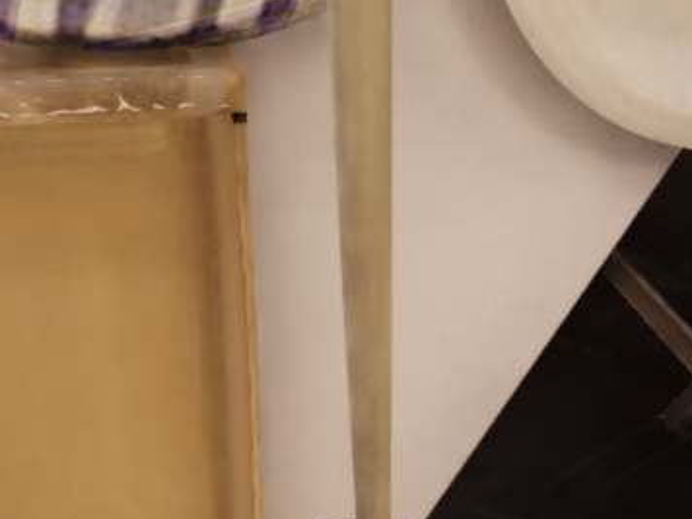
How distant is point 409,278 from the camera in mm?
251

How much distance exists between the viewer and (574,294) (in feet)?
0.873

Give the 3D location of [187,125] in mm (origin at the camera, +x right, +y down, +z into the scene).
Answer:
(-33, -28, 217)

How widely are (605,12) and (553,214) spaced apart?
0.053m

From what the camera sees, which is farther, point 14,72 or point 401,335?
point 401,335

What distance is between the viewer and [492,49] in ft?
0.747

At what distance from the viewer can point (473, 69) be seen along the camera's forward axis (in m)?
0.229

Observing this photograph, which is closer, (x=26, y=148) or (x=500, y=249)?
(x=26, y=148)

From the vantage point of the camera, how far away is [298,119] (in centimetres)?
22.5

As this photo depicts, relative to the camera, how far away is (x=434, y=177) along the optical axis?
24.0cm

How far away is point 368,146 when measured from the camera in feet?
0.295

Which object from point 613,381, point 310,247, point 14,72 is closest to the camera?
point 14,72

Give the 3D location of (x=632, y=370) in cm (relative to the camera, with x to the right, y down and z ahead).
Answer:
(37.0, 14.3, 131.0)

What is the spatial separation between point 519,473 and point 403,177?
46.16 inches

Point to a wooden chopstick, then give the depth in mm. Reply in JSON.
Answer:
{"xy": [362, 82], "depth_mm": 86}

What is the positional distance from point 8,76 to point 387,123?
0.092 metres

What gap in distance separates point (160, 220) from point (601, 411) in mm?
1186

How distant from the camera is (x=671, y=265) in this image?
4.077ft
